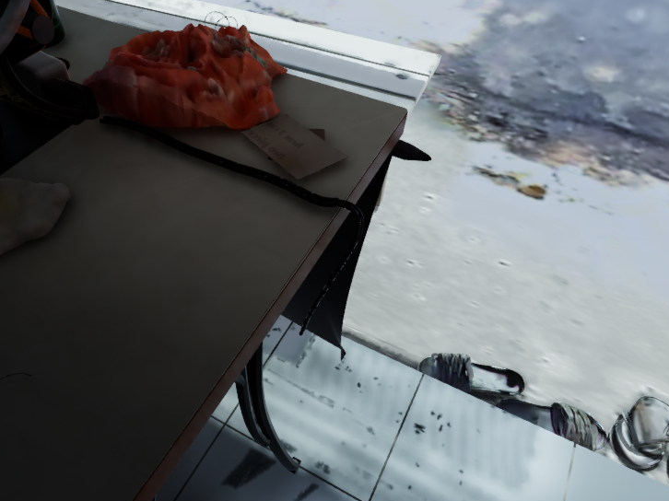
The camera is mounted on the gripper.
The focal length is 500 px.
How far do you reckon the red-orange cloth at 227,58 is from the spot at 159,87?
I get 7.0 centimetres.
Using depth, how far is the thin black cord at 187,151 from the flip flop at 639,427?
Roughly 119.5 centimetres.
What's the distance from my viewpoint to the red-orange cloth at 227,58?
Somewhere near 35.2 centimetres.
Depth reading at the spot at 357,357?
107.2 centimetres or so.
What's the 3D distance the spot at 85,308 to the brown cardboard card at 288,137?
~16.5 centimetres
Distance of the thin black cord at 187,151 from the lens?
I'd say 30.5 centimetres.
